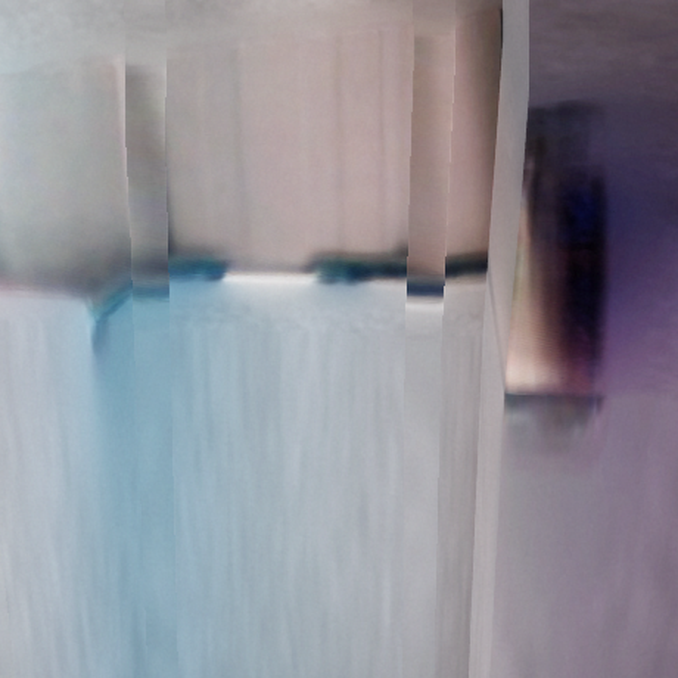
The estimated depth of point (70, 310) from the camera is 1.55 meters.
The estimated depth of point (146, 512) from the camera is 1.69 meters.
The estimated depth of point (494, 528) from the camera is 1.58 meters.
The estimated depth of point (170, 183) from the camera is 1.44 meters.
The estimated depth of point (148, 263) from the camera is 1.49 meters.
